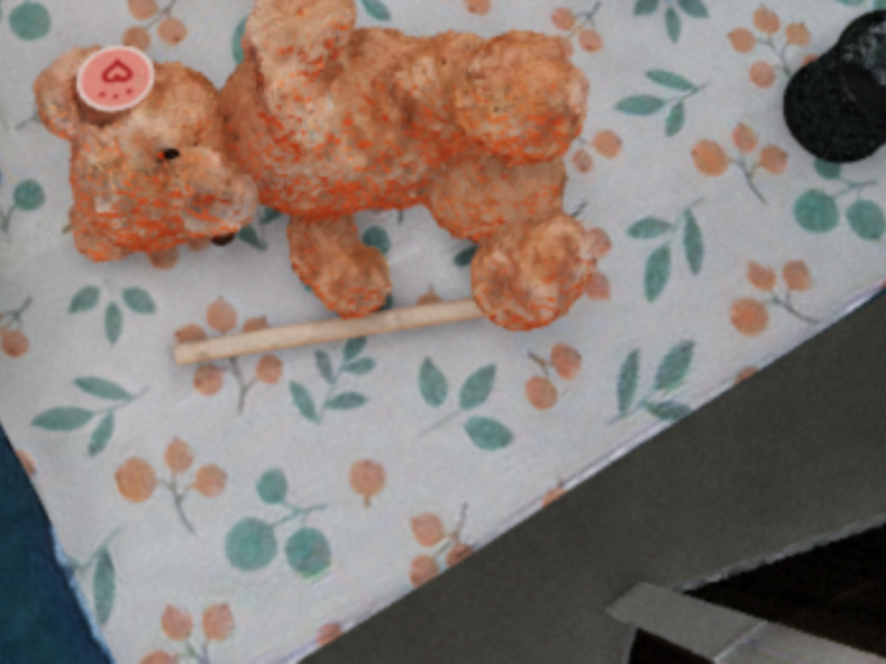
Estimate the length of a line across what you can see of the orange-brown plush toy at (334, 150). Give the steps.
True size ≈ 35.0 cm
Edges: (36, 83), (562, 202)
Apparent size = sqrt((562 - 36)^2 + (202 - 83)^2) = 539 px
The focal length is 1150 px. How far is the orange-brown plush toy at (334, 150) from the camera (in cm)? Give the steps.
Depth = focal length * true size / apparent size = 1150 * 35.0 / 539 = 74.7 cm
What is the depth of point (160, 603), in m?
0.768
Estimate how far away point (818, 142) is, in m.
0.864
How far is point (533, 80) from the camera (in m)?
0.655
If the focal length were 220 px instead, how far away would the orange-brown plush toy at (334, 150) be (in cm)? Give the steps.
Depth = focal length * true size / apparent size = 220 * 35.0 / 539 = 14.3 cm
